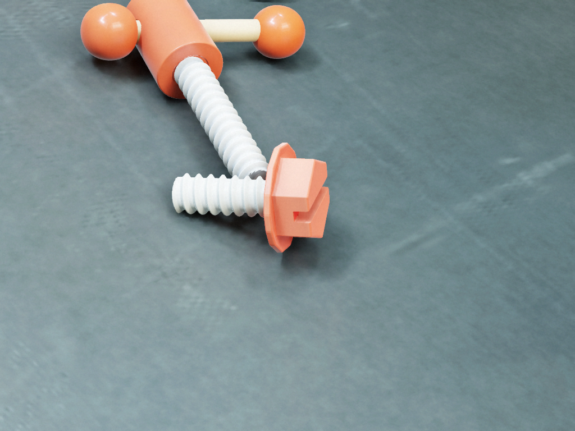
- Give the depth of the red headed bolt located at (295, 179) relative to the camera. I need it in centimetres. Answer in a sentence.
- I'd estimate 48.9cm.
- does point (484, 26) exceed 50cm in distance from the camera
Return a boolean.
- true
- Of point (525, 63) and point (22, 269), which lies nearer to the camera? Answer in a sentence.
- That's point (22, 269).
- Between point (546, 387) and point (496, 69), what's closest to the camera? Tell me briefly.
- Point (546, 387), by the look of it.
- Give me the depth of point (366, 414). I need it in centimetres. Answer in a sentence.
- That's 46.2cm.
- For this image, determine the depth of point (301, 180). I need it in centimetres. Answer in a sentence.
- It's 48.9cm away.
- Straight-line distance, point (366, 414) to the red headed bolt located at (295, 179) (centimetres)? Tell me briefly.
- Close to 7.6cm.
